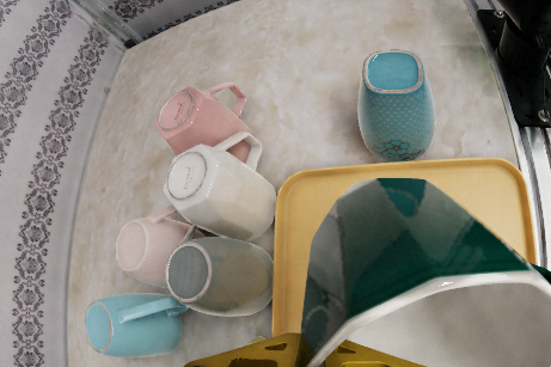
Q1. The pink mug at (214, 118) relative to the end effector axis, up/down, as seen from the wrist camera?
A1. On the wrist cam picture, the pink mug at (214, 118) is away from where the fingers aim, vertically, by 56 mm up.

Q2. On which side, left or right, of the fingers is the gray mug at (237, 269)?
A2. To grasp the gray mug at (237, 269), the jaws have to slide left.

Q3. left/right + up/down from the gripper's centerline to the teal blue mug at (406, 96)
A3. You point straight at the teal blue mug at (406, 96) after moving 72 mm right and 79 mm up.

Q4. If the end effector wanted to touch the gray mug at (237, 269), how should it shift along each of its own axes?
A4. In the end effector's own frame, reaching the gray mug at (237, 269) takes a move of 65 mm left, 66 mm down and 151 mm forward.

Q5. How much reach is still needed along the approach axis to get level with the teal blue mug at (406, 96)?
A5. Depth-wise, along the approach, the teal blue mug at (406, 96) lies in front of the fingers by 175 mm.

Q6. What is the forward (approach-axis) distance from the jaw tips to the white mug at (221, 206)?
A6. For the fingertips to be even with the white mug at (221, 206), the arm must advance 174 mm.

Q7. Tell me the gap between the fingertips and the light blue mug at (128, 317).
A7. Distance from the claw tips to the light blue mug at (128, 317) is estimated at 265 mm.

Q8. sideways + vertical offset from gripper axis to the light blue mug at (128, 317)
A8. Aligning the claw with the light blue mug at (128, 317) in gripper coordinates takes 189 mm left and 125 mm down.

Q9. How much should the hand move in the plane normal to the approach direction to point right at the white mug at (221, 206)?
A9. In the tool frame, pointing the fingers straight at the white mug at (221, 206) calls for a shift of 81 mm left and 17 mm down.

